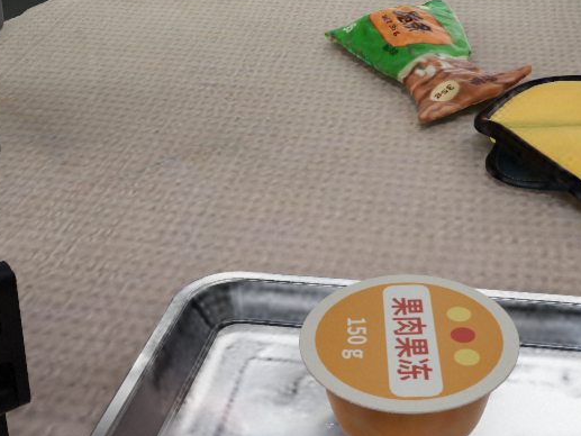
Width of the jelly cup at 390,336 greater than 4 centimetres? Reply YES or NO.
YES.

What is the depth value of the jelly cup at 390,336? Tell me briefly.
Roughly 36 centimetres.

